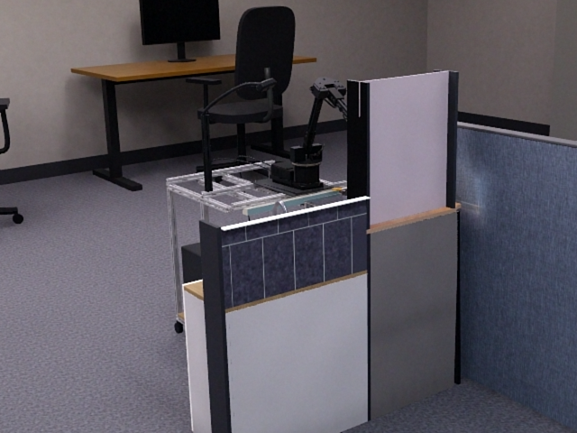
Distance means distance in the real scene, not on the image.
Going straight from point (85, 324) to point (425, 421) covers 1.45 metres.
Out of point (9, 391) and point (85, 324), the one further from the camera is point (85, 324).
Measured from the camera, point (343, 104) is 2.57 metres away.
The camera sees point (560, 141) at a depth of 2.32 metres.
The distance between the lens and point (371, 430) is 2.49 metres.
Seen from the camera, point (261, 327) lies at a depth of 2.23 metres.
Along the camera's viewing axis, point (425, 421) is 2.53 metres out.
The distance of point (371, 430) from point (9, 391) is about 1.20 metres.
